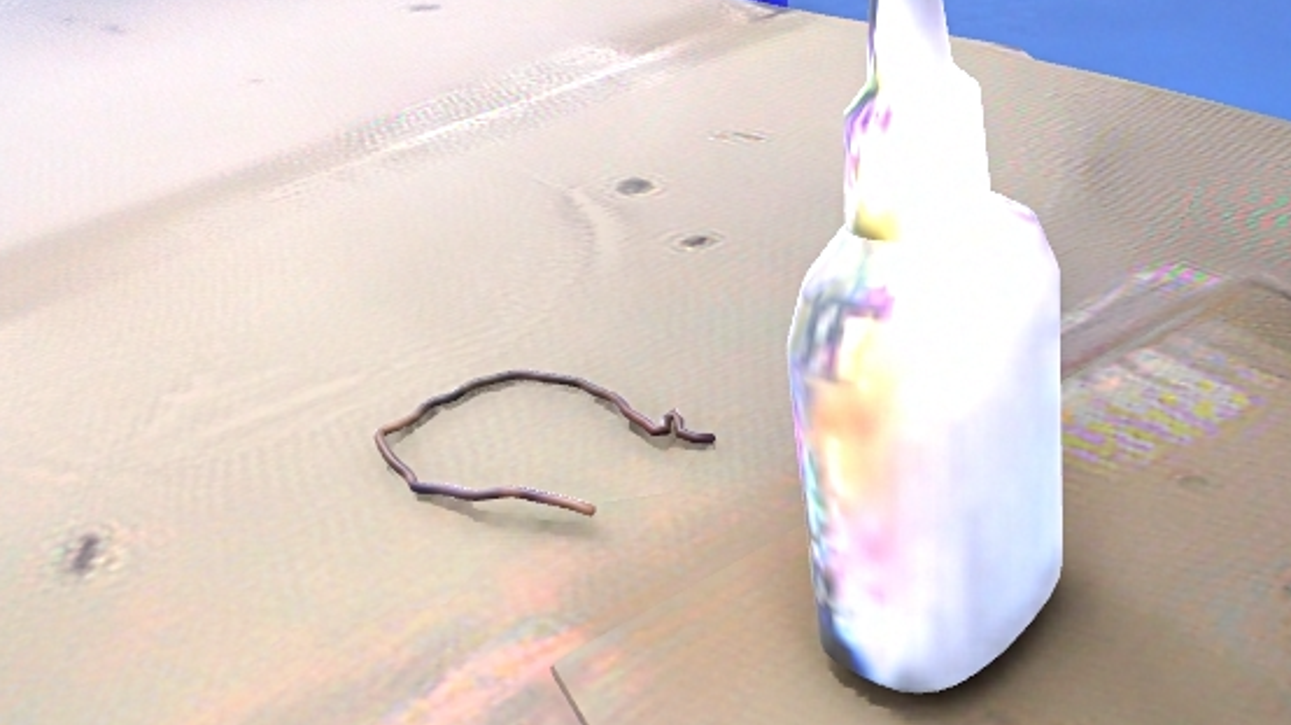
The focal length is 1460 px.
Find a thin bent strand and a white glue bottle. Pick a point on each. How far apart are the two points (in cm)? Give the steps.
Thin bent strand: pixel (392, 460), depth ≈ 27.3 cm
White glue bottle: pixel (914, 271), depth ≈ 17.3 cm
Difference across the image ≈ 8.3 cm
Depth difference = 27.3 - 17.3 = 10.0 cm
Total distance = √(difference across the image² + depth difference²) = √(8.3² + 10.0²) = 13.0 cm
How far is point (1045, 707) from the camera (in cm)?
19.5
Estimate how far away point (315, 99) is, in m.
0.47
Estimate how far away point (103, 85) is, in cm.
52.5
